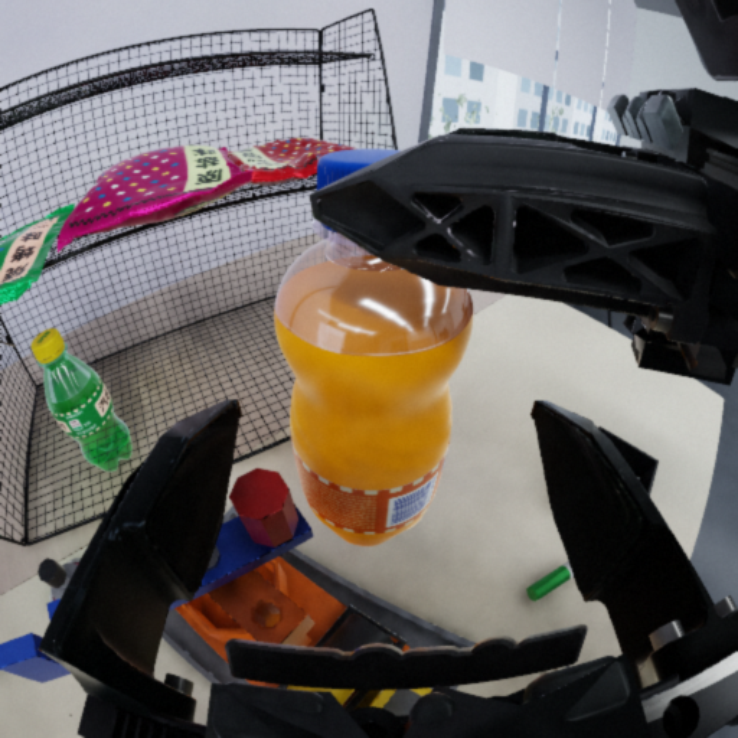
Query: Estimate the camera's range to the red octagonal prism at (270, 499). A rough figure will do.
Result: 10 centimeters
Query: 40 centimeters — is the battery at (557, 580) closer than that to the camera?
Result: Yep
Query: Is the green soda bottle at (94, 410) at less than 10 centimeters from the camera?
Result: Nope
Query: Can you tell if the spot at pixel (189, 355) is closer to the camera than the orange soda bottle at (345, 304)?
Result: Nope
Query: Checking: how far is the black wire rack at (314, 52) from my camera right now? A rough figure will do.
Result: 28 centimeters
